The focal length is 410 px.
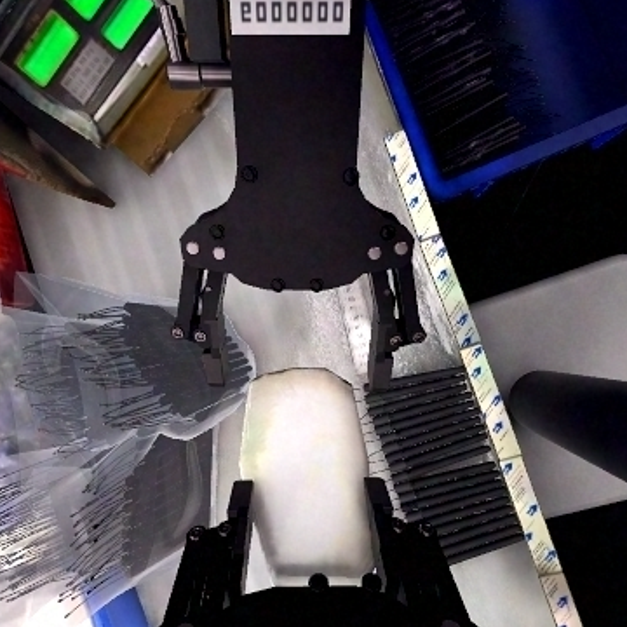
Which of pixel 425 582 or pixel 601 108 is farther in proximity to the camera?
pixel 601 108

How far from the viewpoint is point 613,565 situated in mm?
1038

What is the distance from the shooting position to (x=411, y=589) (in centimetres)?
12.1

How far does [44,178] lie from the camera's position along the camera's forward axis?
1.283 feet

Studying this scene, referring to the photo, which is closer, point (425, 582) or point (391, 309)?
point (425, 582)

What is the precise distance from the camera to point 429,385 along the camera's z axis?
1.363ft

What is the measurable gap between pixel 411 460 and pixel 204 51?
1.254ft

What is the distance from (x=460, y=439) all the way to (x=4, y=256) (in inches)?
21.51

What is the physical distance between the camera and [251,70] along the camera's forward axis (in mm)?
138

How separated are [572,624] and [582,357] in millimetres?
604

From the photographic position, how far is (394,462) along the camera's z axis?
41.6cm

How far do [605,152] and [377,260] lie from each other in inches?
50.17

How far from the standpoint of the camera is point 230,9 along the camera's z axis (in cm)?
13.1

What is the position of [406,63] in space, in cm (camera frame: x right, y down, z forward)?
(12.0, -32.1, 57.5)

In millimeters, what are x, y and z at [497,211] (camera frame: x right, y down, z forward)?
(494, -265, 1164)

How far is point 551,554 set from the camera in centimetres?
38.8

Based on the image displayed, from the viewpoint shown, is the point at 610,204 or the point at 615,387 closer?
the point at 615,387
